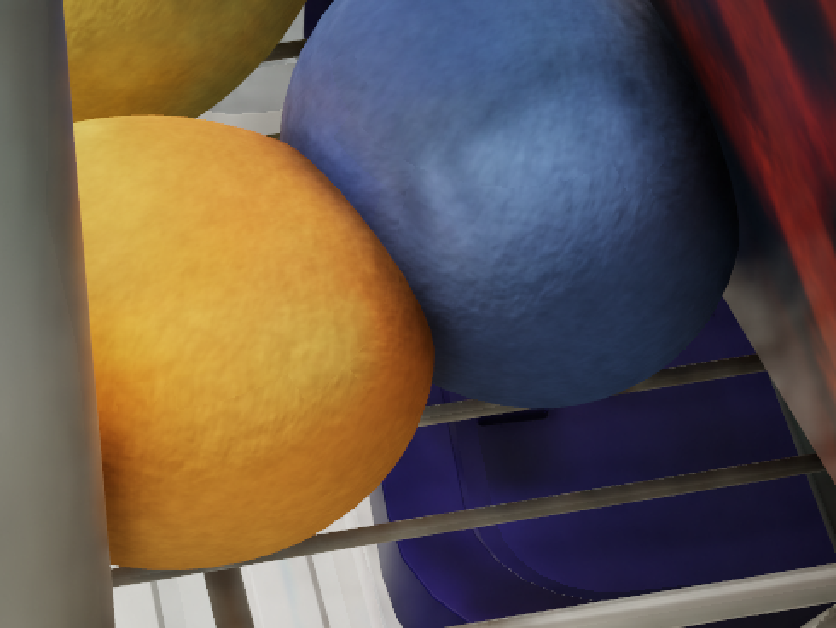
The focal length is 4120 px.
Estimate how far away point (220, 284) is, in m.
0.52
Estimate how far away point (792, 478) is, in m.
1.01
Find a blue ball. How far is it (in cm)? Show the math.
Location: (580, 135)
Edges: (350, 203), (736, 203)
Size in the image = 736 - 350 = 386 px
Physical size ~ 5.2 cm
Depth = focal length * physical size / size in the image = 4120 * 5.2 / 386 = 55.5 cm
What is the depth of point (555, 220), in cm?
52.8
